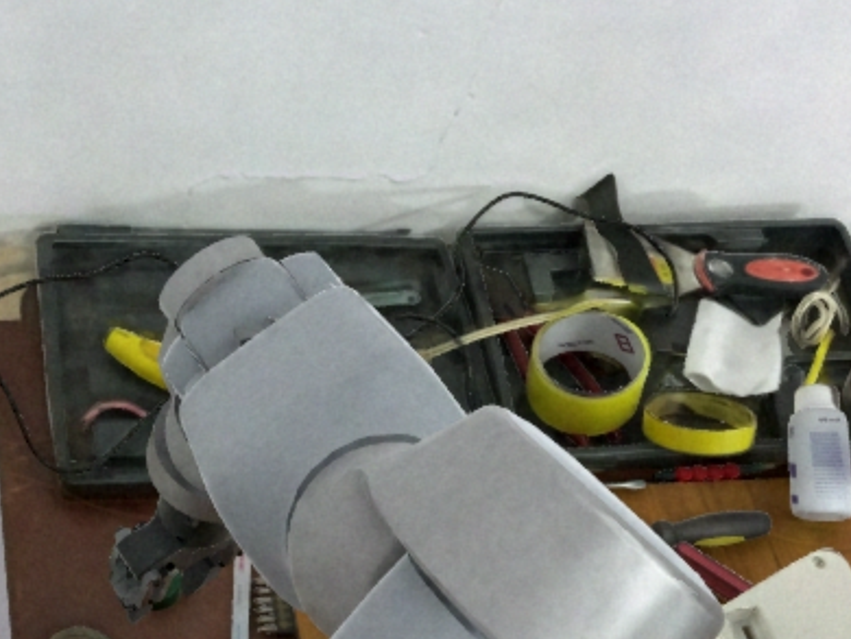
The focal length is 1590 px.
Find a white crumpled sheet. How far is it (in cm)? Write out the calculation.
Position in the image: (725, 350)
Opposite edges: (689, 343), (782, 359)
Apparent size = √((782 - 689)² + (359 - 343)²) = 94 px
True size ≈ 7.4 cm
Distance from the camera = focal length × true size / apparent size = 1590 × 7.4 / 94 = 125.2 cm
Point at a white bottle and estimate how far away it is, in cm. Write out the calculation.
Position in the image: (830, 496)
Opposite edges: (818, 407), (823, 520)
Apparent size = √((823 - 818)² + (520 - 407)²) = 113 px
True size ≈ 8.5 cm
Distance from the camera = focal length × true size / apparent size = 1590 × 8.5 / 113 = 119.6 cm
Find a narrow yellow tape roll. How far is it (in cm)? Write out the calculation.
Position in the image: (681, 395)
Opposite edges: (644, 416), (756, 428)
Apparent size = √((756 - 644)² + (428 - 416)²) = 113 px
True size ≈ 8.3 cm
Distance from the camera = focal length × true size / apparent size = 1590 × 8.3 / 113 = 116.8 cm
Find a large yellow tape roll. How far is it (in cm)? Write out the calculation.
Position in the image: (627, 356)
Opposite edges: (575, 431), (599, 312)
Apparent size = √((599 - 575)² + (431 - 312)²) = 121 px
True size ≈ 9.7 cm
Distance from the camera = focal length × true size / apparent size = 1590 × 9.7 / 121 = 127.5 cm
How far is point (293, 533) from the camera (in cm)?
53.6
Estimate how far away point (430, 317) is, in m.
1.27
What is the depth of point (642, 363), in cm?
120.0
